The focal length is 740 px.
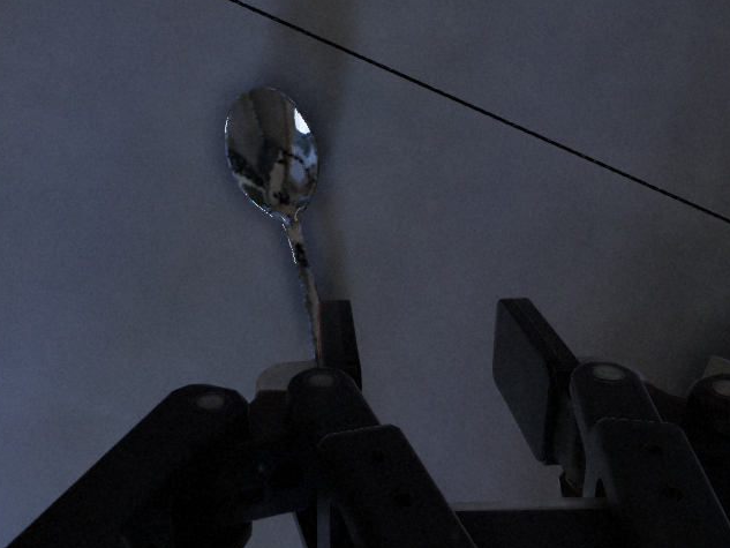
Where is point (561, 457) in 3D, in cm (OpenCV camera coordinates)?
(3.6, 3.4, 14.0)

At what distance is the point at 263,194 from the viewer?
0.308 m

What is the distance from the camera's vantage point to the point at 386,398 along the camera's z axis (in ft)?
1.089

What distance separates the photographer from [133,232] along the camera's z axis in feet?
1.015

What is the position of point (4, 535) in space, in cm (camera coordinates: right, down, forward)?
(-16.1, 11.7, 32.6)

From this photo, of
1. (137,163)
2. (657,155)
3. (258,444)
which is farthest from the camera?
(657,155)

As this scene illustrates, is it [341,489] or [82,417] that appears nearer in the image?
[341,489]

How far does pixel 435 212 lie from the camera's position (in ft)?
1.051

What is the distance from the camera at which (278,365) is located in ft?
0.463

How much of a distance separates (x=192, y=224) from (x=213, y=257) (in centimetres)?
1.7

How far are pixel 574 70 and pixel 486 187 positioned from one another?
0.061 m

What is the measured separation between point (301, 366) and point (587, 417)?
0.053 meters

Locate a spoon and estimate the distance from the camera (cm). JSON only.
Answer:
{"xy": [271, 171], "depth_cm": 30.6}

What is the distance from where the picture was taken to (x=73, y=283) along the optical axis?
0.310 metres

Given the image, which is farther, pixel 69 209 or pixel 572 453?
pixel 69 209

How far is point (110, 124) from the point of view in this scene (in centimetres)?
30.1

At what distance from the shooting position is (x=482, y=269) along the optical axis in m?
0.326
